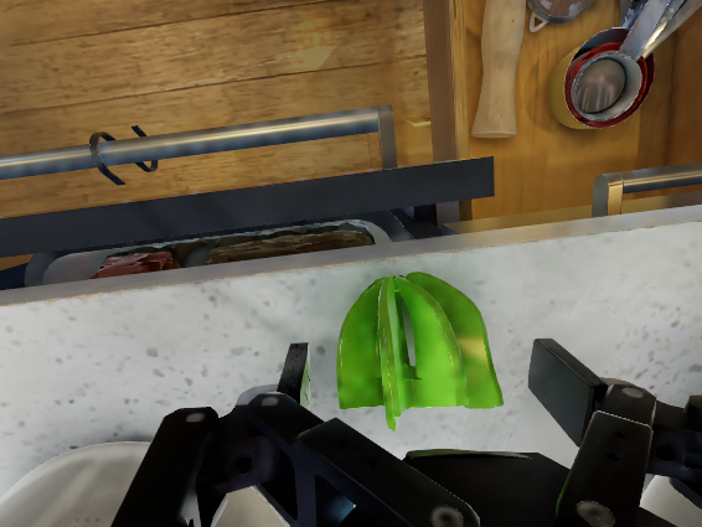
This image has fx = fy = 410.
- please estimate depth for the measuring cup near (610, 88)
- About 0.420 metres
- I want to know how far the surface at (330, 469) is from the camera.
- About 0.080 metres
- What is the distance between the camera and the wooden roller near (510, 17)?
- About 0.398 metres
